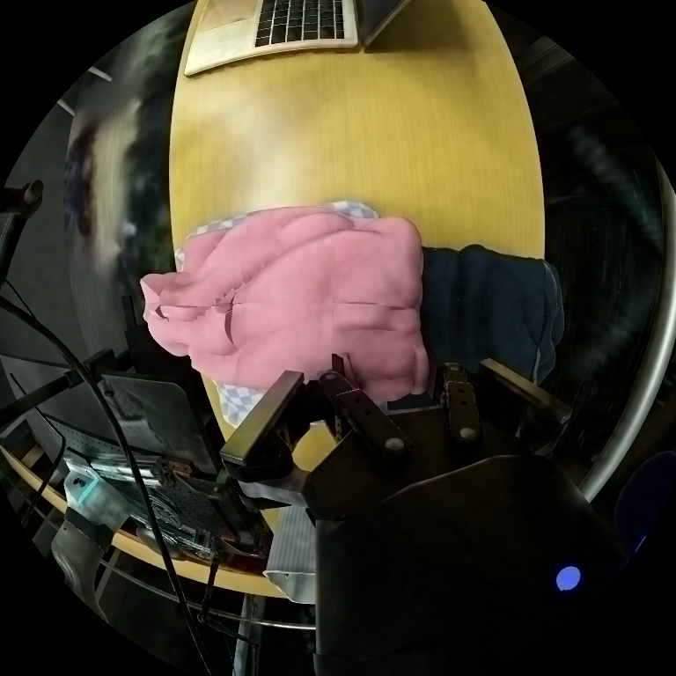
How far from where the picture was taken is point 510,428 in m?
0.100

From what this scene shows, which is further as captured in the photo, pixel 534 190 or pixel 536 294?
pixel 534 190

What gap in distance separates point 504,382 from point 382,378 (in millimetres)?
74

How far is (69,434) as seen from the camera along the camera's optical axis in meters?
0.337

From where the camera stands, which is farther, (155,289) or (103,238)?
(103,238)

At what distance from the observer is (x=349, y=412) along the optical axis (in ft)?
0.296

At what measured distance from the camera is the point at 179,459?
33.0cm

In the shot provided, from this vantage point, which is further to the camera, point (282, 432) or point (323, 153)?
point (323, 153)

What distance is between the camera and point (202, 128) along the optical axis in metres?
0.185

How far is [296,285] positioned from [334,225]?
0.048 meters

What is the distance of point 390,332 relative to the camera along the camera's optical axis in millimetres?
151

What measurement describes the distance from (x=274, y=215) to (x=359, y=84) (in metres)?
0.201

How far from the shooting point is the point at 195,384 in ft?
3.346

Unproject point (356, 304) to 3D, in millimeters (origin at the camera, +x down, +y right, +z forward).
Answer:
(-19, 10, 144)

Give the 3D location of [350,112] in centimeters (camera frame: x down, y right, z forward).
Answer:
(-23.4, 1.3, 18.8)

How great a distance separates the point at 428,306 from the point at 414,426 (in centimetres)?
16.3

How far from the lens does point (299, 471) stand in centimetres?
7.7

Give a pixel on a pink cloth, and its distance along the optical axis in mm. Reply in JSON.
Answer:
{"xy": [364, 288], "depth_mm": 141}
